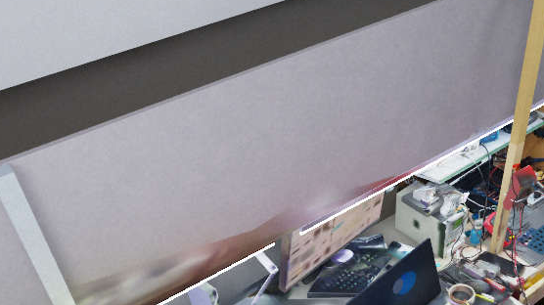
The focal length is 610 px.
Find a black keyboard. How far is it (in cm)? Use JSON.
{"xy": [356, 271], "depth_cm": 232.6}
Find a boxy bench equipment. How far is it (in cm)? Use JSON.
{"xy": [449, 203], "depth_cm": 229.4}
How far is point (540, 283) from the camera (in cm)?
228.1
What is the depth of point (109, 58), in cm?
148.8
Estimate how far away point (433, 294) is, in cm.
219.5
